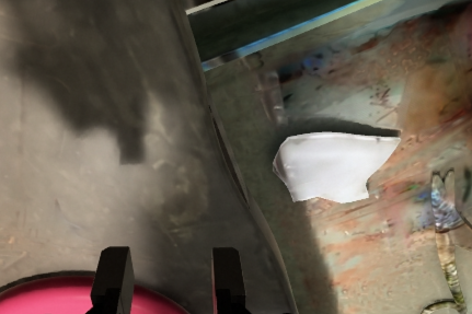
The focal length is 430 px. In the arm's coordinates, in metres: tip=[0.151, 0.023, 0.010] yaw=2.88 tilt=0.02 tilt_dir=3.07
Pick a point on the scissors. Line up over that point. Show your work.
Scissors: at (458, 234)
Going straight down, the gripper lands at: (173, 188)
Offset right in the picture ≈ 0.202 m
Offset up in the picture ≈ -0.116 m
Picture right, in the arm's axes = (cos(yaw), sin(yaw)) = (cos(2.88), sin(2.88)) = (-0.966, 0.259)
Picture up, in the arm's axes = (-sin(yaw), cos(yaw)) = (-0.259, -0.966)
Move = offset right × picture right + offset up × picture up = 0.202 × (-0.966, 0.259) + (-0.116) × (-0.259, -0.966) = (-0.165, 0.164) m
Goal = tip + move = (0.151, 0.023) + (-0.165, 0.164) = (-0.014, 0.187) m
Length of the move = √((-0.165)² + 0.164²) = 0.233 m
Lined up before moving (within 0.02 m)? 0.233 ≥ 0.02, so no
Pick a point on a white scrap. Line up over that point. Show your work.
White scrap: at (330, 164)
Going straight down, the gripper lands at: (173, 188)
Offset right in the picture ≈ 0.093 m
Offset up in the picture ≈ -0.045 m, ignoring height (the point only appears above the landing spot because of the viewpoint)
Picture right, in the arm's axes = (cos(yaw), sin(yaw)) = (cos(2.88), sin(2.88)) = (-0.966, 0.259)
Picture up, in the arm's axes = (-sin(yaw), cos(yaw)) = (-0.259, -0.966)
Move = offset right × picture right + offset up × picture up = 0.093 × (-0.966, 0.259) + (-0.045) × (-0.259, -0.966) = (-0.078, 0.068) m
Goal = tip + move = (0.151, 0.023) + (-0.078, 0.068) = (0.073, 0.091) m
Length of the move = √((-0.078)² + 0.068²) = 0.103 m
Lined up before moving (within 0.02 m)? 0.103 ≥ 0.02, so no
